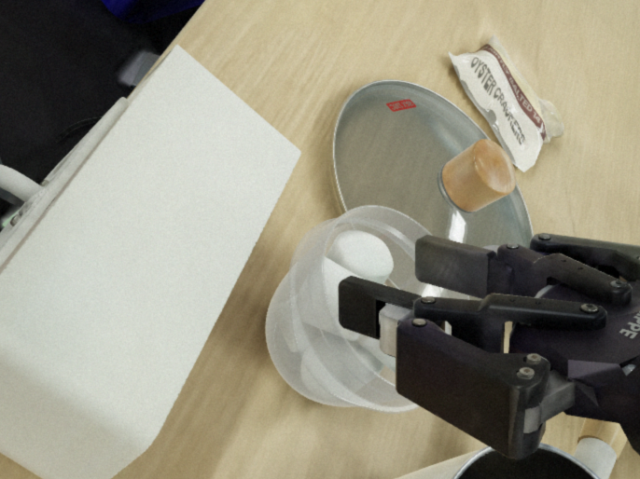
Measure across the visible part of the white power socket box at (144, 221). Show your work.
Actual size ≈ 17.8 cm
Edges: (1, 453), (228, 88)
Size in the image = √((228 − 1)² + (453 − 88)²) = 430 px
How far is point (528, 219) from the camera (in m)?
0.577
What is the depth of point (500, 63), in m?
0.622
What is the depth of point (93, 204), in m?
0.316
